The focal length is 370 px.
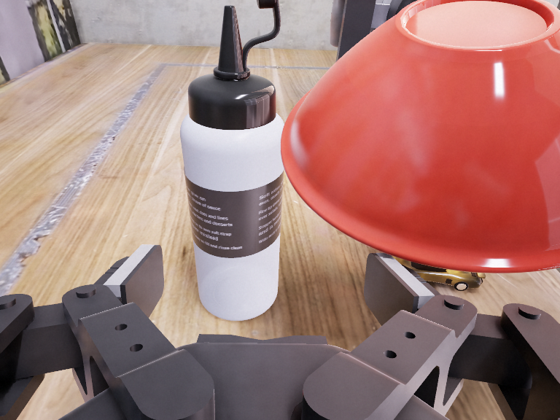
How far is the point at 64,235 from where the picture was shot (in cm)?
33.9

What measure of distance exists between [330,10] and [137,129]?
2.447 feet

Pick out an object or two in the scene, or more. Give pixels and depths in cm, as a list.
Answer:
- white bottle [230,273]: 23.6 cm

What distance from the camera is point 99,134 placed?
52.6cm

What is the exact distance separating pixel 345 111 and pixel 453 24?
0.178 feet

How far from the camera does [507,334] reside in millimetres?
97

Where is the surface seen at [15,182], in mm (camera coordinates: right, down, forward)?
(-295, -31, 411)

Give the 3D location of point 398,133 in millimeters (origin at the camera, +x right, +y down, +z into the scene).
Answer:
(43, -28, 133)

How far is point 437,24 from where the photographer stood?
5.85 inches

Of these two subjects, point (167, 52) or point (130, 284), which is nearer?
point (130, 284)

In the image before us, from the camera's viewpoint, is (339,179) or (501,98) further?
(339,179)

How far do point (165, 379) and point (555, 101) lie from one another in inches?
5.53

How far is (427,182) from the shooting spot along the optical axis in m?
0.128

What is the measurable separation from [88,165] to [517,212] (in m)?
0.458

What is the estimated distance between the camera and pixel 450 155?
0.411 ft

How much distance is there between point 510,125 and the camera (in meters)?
0.121

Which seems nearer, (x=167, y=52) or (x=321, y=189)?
(x=321, y=189)

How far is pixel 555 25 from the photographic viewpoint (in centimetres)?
12.9
